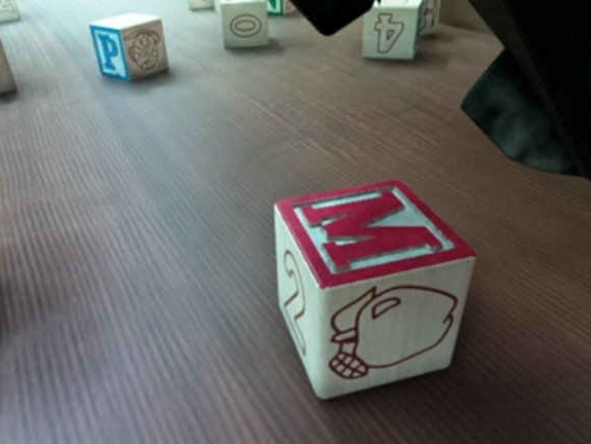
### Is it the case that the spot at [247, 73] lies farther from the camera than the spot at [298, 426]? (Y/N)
Y

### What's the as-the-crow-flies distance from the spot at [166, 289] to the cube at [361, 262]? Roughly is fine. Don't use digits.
six centimetres

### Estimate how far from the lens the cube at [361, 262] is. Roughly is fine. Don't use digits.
nine centimetres

